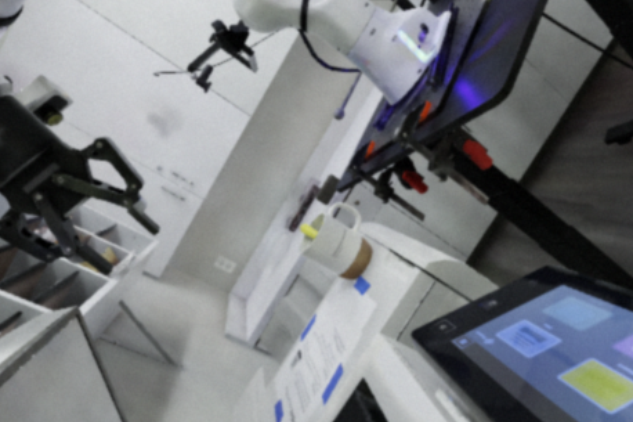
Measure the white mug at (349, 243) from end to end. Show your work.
Real size ≈ 13.3 cm
Edge pixels: (312, 222), (371, 256)
Size in the image = sqrt((371 - 312)^2 + (256 - 222)^2) = 68 px
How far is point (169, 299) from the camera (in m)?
1.77
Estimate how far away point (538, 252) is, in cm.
170.5
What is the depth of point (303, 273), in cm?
101.8
